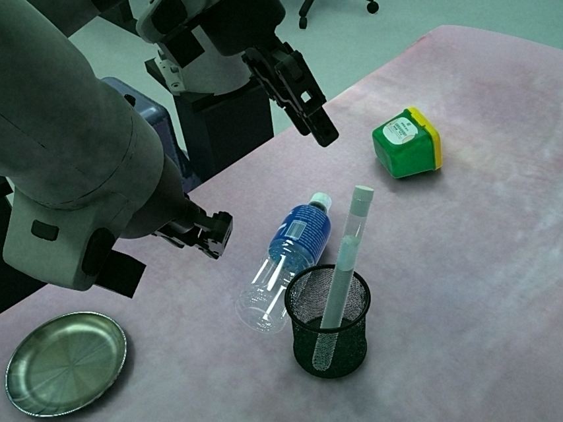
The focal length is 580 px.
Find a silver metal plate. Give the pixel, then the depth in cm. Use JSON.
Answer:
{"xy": [74, 380], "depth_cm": 66.8}

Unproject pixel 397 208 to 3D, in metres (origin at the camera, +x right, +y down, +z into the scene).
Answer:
(0.164, -0.003, 0.825)

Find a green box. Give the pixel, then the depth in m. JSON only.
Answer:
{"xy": [410, 147], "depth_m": 0.832}

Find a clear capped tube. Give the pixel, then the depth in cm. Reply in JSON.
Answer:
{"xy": [358, 211], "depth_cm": 59.1}

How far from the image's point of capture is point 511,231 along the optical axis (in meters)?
0.77

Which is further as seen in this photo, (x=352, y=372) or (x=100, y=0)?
(x=352, y=372)

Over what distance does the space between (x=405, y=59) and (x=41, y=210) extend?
2.929 ft

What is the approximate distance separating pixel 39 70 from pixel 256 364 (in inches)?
18.01

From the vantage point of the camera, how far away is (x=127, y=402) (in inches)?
25.32

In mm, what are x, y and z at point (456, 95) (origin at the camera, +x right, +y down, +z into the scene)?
(306, -202, 1018)

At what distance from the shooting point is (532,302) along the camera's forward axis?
68.7cm

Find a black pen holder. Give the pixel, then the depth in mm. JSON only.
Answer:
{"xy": [303, 355], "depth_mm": 633}

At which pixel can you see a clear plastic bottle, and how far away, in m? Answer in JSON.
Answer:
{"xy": [291, 250], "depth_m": 0.701}

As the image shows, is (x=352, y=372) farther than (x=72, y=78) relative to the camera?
Yes

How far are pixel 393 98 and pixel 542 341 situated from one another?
522 millimetres

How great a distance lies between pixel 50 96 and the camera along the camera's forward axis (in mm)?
295

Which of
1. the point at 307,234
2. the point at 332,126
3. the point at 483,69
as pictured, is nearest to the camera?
the point at 332,126

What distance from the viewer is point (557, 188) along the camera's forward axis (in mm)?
824

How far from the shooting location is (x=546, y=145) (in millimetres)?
895

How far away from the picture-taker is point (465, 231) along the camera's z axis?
0.78m

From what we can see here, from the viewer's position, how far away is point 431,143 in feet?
2.73

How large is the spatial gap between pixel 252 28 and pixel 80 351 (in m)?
0.43
